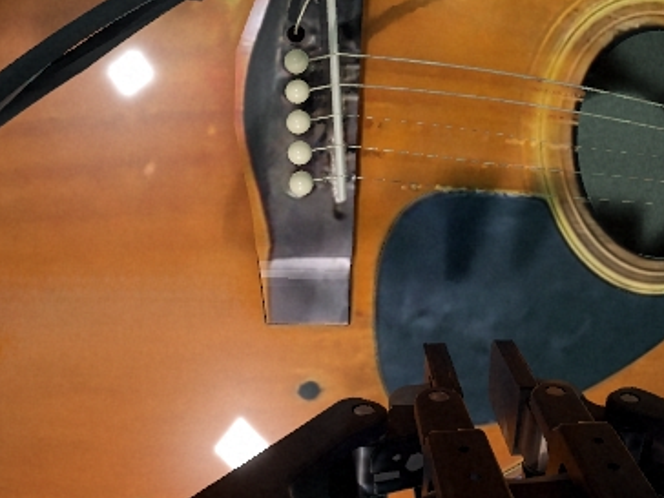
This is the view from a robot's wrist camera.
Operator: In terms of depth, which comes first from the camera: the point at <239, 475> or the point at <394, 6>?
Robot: The point at <239, 475>
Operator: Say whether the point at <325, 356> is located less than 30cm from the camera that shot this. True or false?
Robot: True
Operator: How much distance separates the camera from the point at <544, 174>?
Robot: 19.3cm
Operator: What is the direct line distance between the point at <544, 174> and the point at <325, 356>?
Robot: 10.9cm
